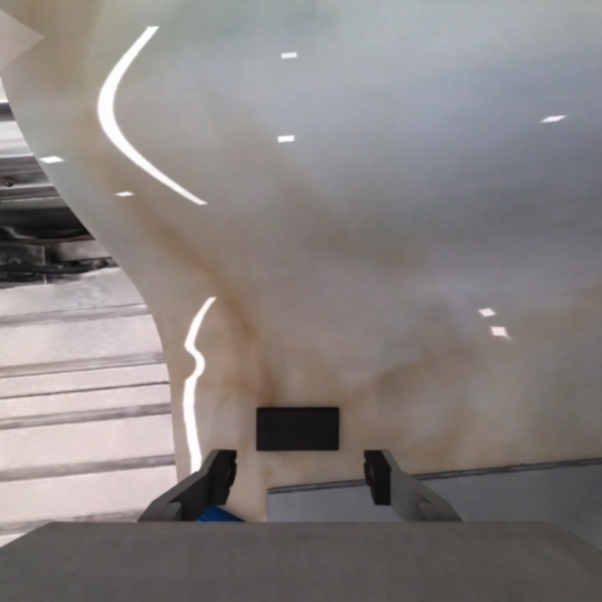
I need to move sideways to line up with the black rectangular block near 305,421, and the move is 0.4 centimeters to the right.
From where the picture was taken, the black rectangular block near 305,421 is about 14.3 centimeters away.
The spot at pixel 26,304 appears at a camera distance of 14.8 centimeters.
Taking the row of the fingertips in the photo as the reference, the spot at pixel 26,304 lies above it.
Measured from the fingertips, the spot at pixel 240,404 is 5.9 centimeters away.
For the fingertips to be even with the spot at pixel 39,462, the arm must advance 2.9 centimeters.
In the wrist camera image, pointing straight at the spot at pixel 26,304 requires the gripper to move up.
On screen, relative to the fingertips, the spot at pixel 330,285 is higher.
